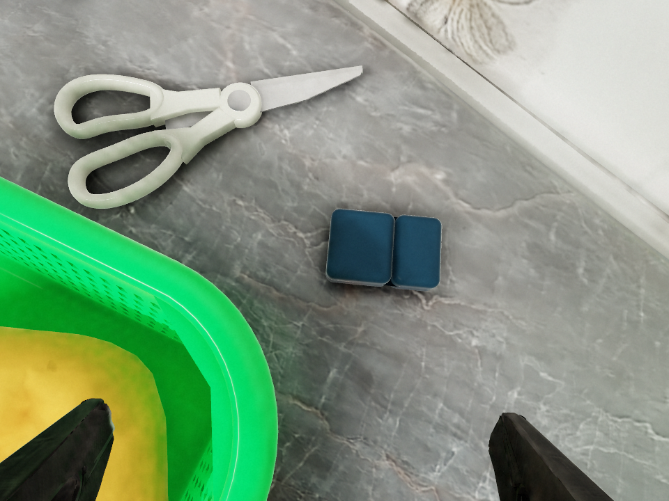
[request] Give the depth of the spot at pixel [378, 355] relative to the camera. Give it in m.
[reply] approx. 0.245 metres
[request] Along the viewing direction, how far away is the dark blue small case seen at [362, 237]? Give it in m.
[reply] approx. 0.235 metres
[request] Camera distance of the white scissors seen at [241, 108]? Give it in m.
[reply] approx. 0.259 metres
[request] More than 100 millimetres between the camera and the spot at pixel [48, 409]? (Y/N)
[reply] Y
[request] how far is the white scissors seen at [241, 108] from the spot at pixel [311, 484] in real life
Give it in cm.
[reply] approx. 22.2 centimetres
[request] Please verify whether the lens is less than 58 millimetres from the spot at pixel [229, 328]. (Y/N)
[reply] N
